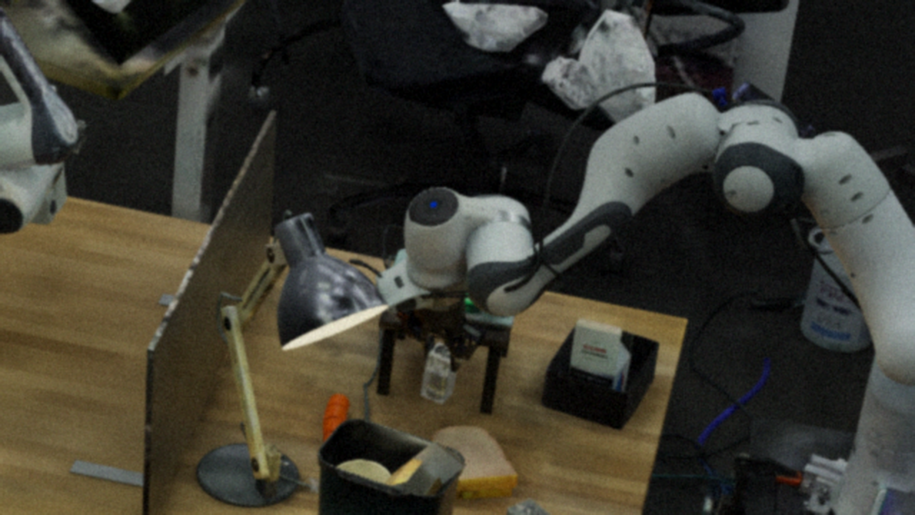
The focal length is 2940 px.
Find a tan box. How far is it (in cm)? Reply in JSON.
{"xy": [432, 464], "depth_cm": 403.8}
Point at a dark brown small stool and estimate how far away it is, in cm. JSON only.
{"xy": [496, 341], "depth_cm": 439.0}
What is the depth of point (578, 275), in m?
6.224
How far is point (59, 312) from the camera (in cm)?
458.3
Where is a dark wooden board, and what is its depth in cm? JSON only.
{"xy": [177, 341], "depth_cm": 415.1}
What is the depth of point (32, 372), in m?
4.436
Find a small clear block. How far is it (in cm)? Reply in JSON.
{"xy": [439, 366], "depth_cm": 435.1}
